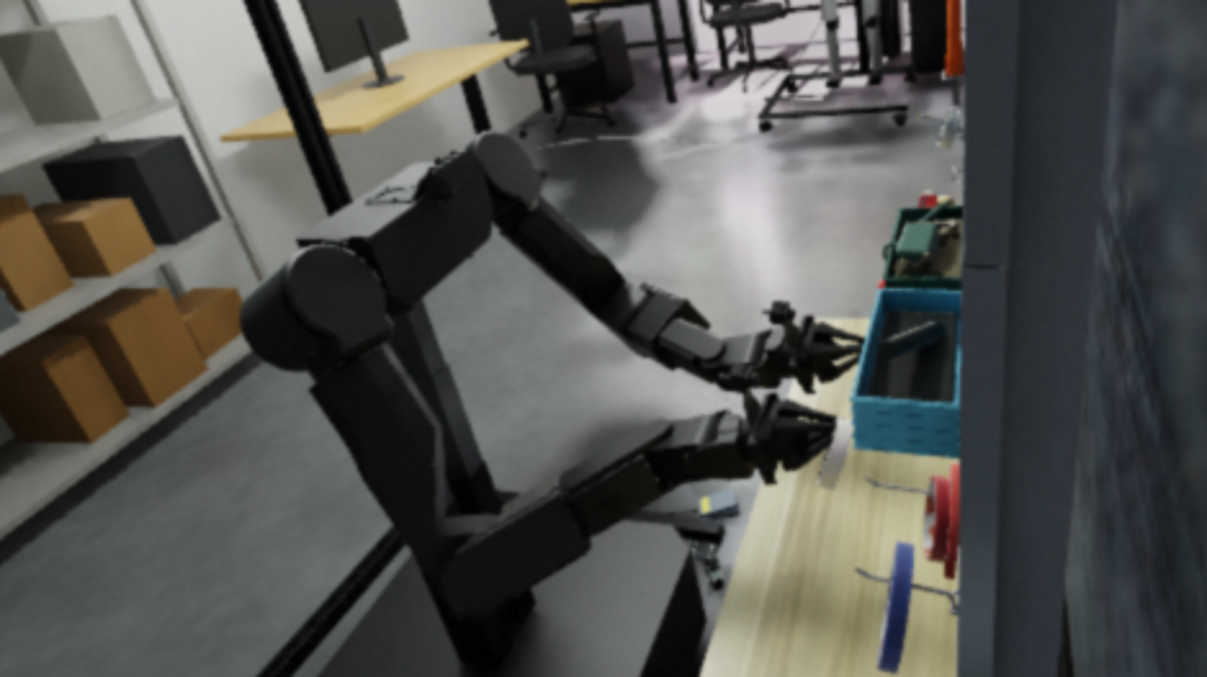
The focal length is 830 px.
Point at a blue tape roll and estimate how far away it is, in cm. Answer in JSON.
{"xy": [899, 590], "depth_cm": 70.9}
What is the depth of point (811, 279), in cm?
312.1
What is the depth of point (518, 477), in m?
2.332
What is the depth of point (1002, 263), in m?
0.330
